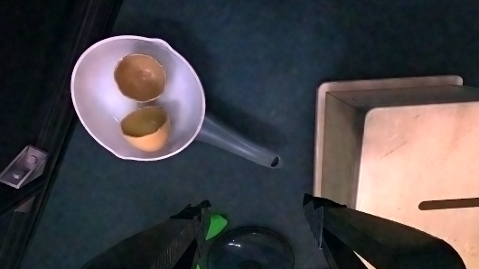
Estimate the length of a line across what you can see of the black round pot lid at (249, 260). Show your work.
True size ≈ 11.5 cm
Edge pixels: (207, 260), (294, 260)
Apparent size = 294 - 207 = 87 px
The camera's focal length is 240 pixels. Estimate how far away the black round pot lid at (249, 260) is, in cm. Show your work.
Distance = focal length * true size / apparent size = 240 * 11.5 / 87 = 31.7 cm
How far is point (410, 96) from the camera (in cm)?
20.0
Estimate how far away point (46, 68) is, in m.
0.213
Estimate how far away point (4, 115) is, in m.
0.190
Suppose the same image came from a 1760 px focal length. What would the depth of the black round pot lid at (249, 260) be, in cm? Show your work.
Distance = focal length * true size / apparent size = 1760 * 11.5 / 87 = 232.6 cm
